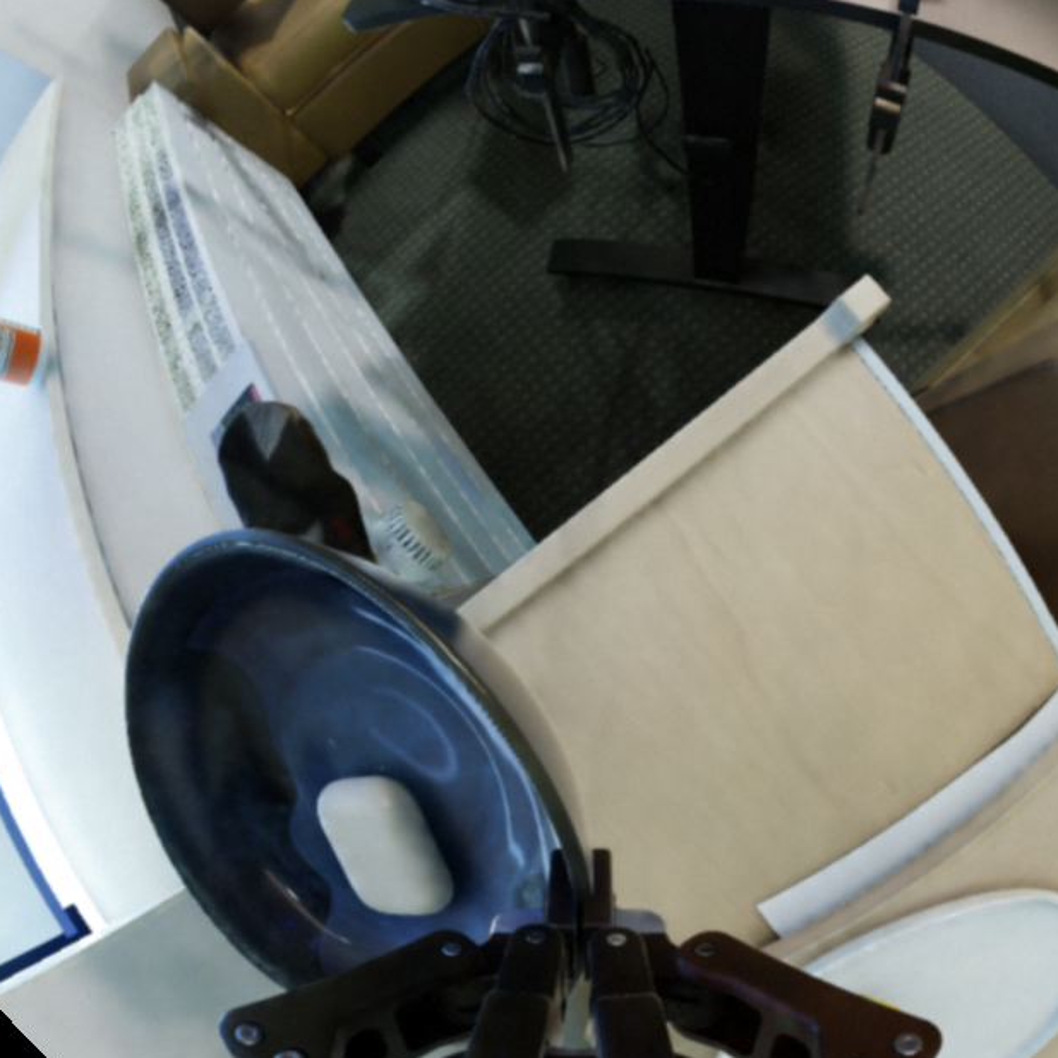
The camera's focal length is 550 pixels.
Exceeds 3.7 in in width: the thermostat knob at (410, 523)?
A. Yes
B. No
B. No
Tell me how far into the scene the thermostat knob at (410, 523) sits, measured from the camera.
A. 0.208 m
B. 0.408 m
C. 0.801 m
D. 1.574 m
B. 0.408 m
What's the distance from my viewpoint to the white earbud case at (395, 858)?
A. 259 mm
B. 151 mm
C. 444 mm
B. 151 mm
